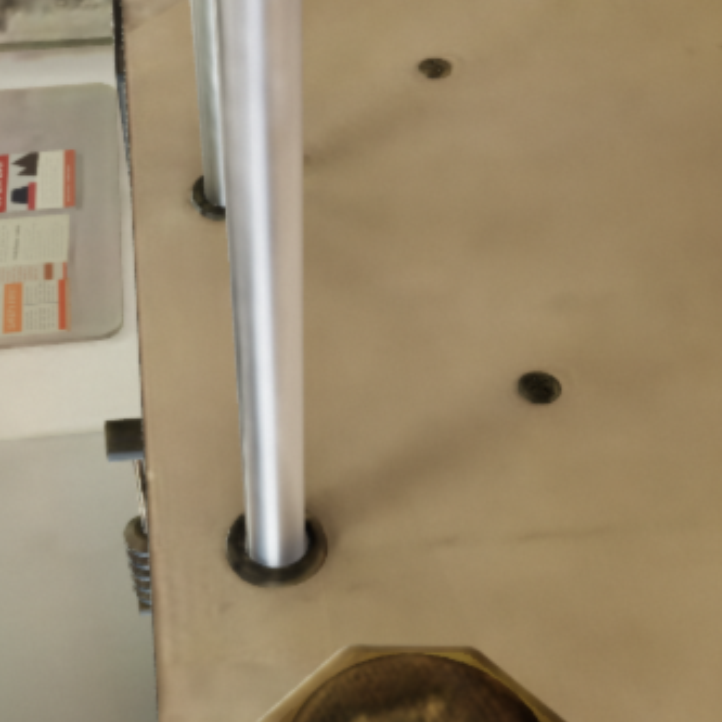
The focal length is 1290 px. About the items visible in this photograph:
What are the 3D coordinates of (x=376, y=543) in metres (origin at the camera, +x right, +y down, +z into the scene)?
(0.004, 0.050, 0.349)

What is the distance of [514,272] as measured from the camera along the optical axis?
425mm

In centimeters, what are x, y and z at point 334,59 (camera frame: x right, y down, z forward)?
(-1.0, -11.7, 50.7)

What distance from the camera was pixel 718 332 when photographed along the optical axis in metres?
0.41

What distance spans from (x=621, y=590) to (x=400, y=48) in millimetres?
257

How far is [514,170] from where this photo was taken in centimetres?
46.2

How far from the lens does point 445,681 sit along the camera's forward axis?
0.415ft

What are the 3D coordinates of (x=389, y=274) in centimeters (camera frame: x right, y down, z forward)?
(0.9, -2.8, 42.3)

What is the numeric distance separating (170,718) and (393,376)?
0.13 metres

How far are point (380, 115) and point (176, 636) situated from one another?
231 millimetres

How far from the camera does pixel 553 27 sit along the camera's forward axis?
1.726ft

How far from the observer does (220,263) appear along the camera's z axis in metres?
0.42

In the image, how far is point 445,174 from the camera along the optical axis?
459 millimetres

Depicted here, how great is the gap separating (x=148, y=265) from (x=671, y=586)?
195mm

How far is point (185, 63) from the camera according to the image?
50.2 centimetres

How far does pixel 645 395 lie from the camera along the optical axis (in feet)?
1.28
